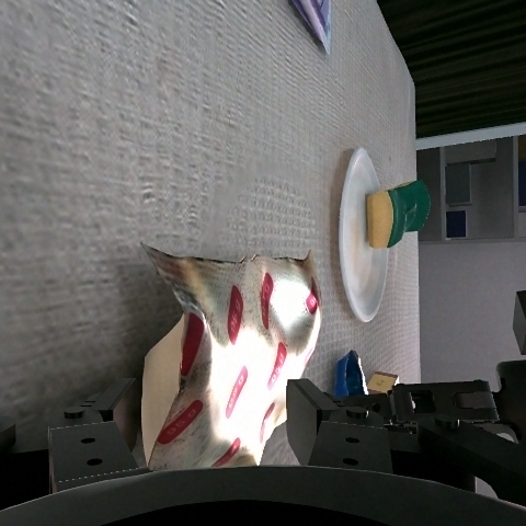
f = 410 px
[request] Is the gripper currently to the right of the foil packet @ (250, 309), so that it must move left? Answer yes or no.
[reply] no
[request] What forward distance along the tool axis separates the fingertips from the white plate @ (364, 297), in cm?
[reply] 29.6 centimetres
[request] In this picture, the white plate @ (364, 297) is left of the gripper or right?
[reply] right
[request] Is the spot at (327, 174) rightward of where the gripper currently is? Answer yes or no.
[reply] yes
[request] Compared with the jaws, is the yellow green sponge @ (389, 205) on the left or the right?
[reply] right
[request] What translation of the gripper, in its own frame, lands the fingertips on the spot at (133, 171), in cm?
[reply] 3.2 centimetres to the left, 8.8 centimetres up, 2.4 centimetres forward
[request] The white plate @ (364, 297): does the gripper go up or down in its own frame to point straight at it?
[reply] up
